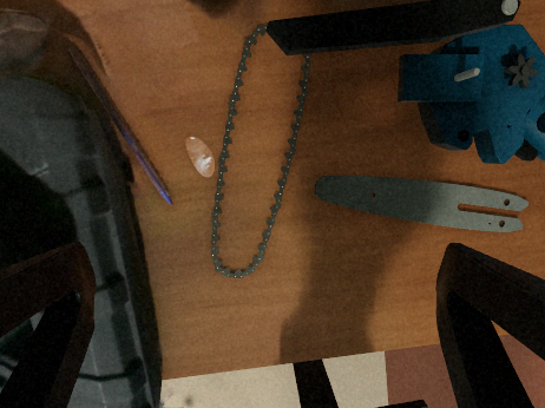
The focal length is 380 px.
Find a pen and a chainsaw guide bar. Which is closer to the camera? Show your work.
Pen: at (79, 63), depth ~ 31.1 cm
Chainsaw guide bar: at (417, 195), depth ~ 34.5 cm
Compare the depths: 31.1 < 34.5
Closer to the camera: pen
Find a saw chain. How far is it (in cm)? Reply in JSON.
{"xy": [270, 222], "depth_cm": 34.4}
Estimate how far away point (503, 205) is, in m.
0.350
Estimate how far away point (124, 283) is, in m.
0.307
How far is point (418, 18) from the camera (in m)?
0.226
